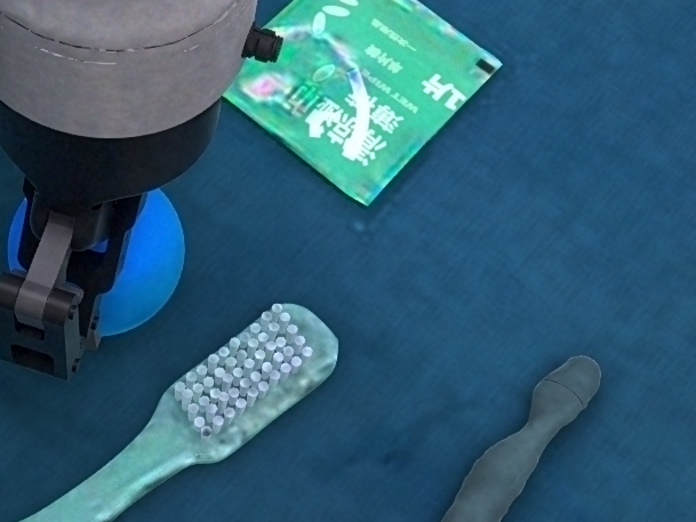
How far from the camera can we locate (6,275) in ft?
2.004

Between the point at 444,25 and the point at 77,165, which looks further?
the point at 444,25

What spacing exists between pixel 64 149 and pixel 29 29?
0.066 metres

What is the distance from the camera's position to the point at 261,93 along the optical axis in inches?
31.29

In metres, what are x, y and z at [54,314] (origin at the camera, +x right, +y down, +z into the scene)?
(-0.093, 0.017, 0.608)

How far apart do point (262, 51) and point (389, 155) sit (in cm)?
23.0

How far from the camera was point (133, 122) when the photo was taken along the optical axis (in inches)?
21.73

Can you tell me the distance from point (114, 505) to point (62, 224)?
0.423 feet

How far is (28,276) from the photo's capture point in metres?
0.612

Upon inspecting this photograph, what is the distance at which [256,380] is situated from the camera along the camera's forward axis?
28.26 inches

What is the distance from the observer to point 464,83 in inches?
31.94

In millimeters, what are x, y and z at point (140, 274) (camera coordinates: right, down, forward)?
(-74, 5, 682)

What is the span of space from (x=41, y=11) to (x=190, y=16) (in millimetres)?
40

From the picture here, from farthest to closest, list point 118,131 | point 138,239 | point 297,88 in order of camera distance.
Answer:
point 297,88
point 138,239
point 118,131

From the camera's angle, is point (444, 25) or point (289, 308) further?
point (444, 25)

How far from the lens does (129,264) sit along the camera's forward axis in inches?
26.73

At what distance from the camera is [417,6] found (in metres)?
0.829
